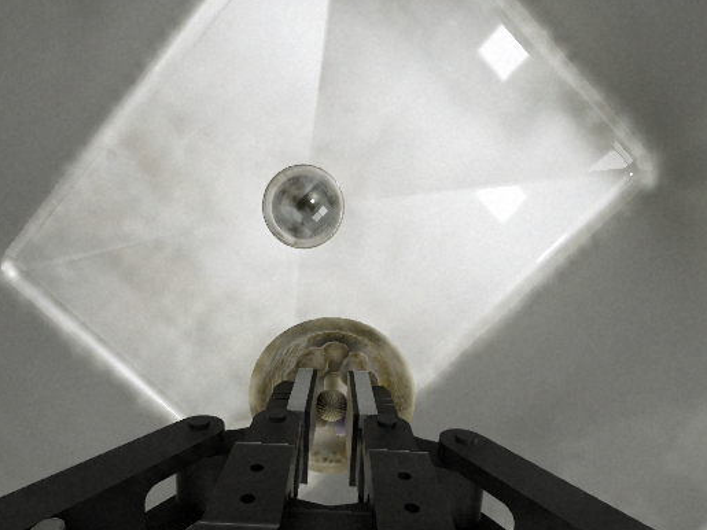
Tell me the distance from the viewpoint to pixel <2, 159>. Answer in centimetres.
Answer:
31.6
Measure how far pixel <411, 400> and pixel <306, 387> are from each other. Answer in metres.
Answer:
0.043
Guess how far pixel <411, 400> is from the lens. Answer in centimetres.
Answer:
15.4
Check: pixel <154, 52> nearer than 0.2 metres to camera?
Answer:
no
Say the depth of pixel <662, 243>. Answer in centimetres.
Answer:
32.1
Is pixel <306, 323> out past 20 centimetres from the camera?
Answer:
no
